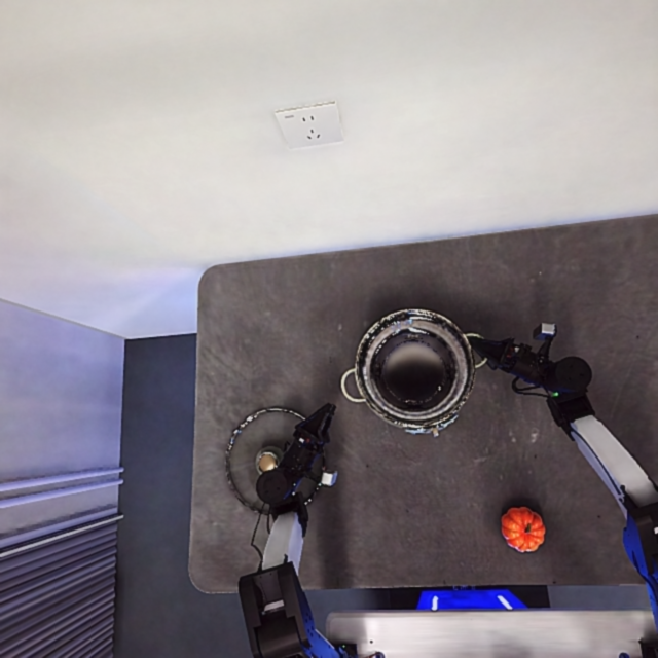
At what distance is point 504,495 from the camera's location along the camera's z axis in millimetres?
973

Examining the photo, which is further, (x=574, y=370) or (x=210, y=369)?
(x=210, y=369)

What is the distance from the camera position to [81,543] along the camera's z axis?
5.384 ft

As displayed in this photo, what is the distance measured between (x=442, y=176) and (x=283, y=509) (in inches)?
27.86

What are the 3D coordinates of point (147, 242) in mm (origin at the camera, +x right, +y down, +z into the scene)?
(-414, -198, 1046)

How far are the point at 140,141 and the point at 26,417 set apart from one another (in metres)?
1.178

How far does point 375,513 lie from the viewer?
39.67 inches

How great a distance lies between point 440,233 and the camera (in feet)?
3.583

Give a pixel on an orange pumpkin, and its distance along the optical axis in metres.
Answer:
(531, 534), 0.905 metres

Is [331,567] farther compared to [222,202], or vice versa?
[331,567]

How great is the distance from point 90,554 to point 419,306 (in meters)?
1.524

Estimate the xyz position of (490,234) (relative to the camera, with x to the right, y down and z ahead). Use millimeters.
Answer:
(386, -224, 1093)

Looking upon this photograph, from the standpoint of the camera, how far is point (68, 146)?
69.5 centimetres

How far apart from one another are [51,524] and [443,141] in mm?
1648

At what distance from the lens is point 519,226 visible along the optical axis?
3.532 feet

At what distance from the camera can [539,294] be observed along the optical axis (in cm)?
104.6

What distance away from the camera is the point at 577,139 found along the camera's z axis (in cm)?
74.9
